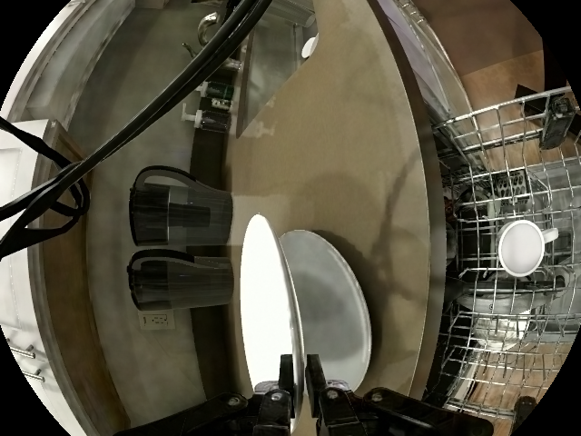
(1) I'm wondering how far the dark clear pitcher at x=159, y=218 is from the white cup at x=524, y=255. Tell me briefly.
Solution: It's about 26.9 in.
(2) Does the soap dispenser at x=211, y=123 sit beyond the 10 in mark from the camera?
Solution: yep
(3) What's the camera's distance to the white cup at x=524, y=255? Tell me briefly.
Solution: 6.5 in or so.
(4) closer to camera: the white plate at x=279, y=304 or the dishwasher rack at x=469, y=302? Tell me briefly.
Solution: The white plate is the nearer one.
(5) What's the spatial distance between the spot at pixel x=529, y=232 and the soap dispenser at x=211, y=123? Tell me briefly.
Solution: About 30.9 in, straight-line.
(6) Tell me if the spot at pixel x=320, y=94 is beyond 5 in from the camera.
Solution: yep
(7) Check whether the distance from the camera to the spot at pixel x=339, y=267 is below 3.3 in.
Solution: nope
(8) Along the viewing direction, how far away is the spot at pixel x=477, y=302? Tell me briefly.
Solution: Roughly 11.6 in.
